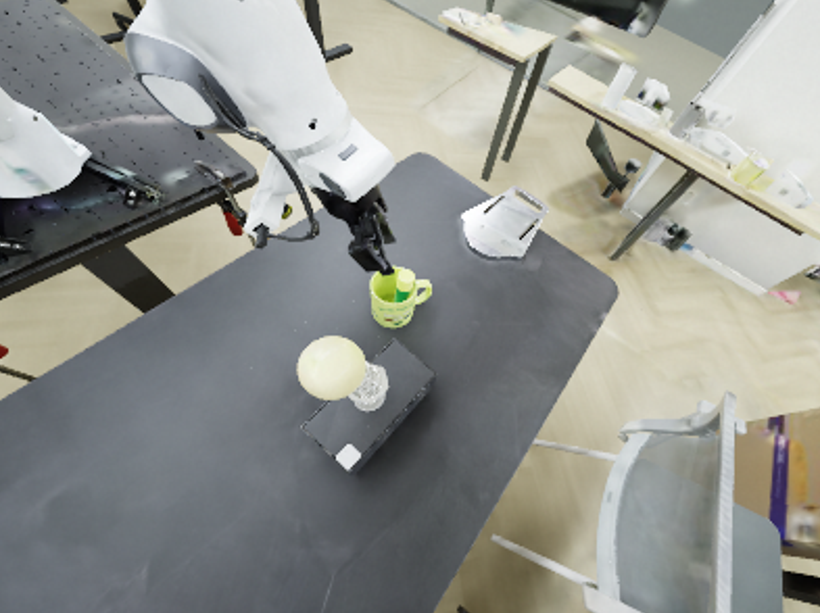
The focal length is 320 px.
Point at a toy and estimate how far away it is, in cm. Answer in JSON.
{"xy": [328, 374], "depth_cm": 34.2}
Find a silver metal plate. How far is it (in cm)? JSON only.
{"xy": [497, 228], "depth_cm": 82.8}
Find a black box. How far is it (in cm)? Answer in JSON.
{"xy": [353, 428], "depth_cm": 48.6}
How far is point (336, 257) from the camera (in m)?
0.714
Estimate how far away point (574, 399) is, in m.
1.475
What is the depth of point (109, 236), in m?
0.614
